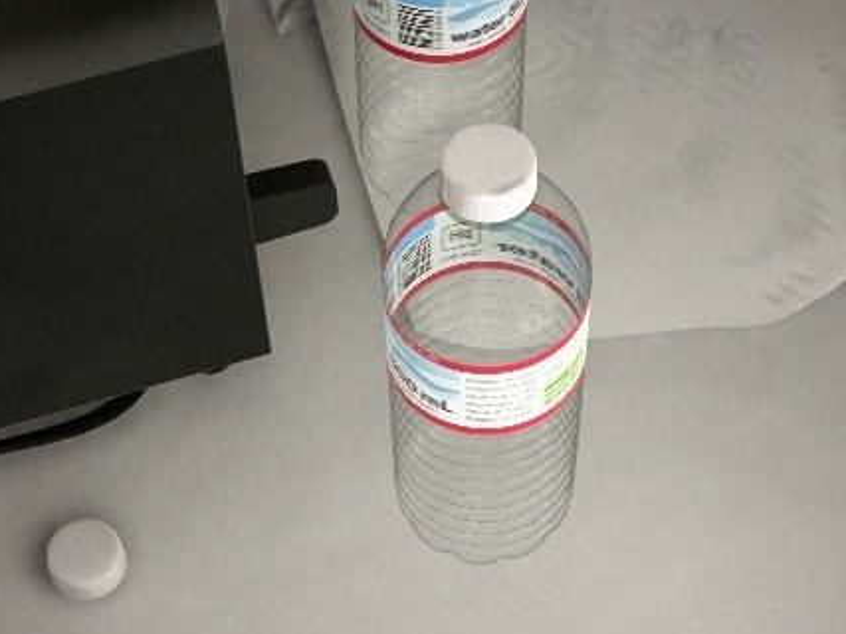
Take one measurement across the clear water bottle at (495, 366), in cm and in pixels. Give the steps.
Physical size ≈ 6.1 cm
Opposite edges: (386, 366), (583, 366)
Apparent size = 583 - 386 = 197 px
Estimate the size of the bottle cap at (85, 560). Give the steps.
Physical size ≈ 2.8 cm
Opposite edges: (73, 521), (98, 597)
Apparent size = sqrt((98 - 73)^2 + (597 - 521)^2) = 80 px
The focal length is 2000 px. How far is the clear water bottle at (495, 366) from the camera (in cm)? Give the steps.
Depth = focal length * physical size / apparent size = 2000 * 6.1 / 197 = 61.9 cm
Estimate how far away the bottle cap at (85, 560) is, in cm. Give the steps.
Depth = focal length * physical size / apparent size = 2000 * 2.8 / 80 = 70.0 cm
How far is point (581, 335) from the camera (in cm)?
59.9
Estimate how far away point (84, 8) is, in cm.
57.3
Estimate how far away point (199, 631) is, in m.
0.694
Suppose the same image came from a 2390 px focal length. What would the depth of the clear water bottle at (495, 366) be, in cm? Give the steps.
Depth = focal length * physical size / apparent size = 2390 * 6.1 / 197 = 74.0 cm
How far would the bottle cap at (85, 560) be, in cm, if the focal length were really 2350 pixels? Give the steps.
Depth = focal length * physical size / apparent size = 2350 * 2.8 / 80 = 82.2 cm
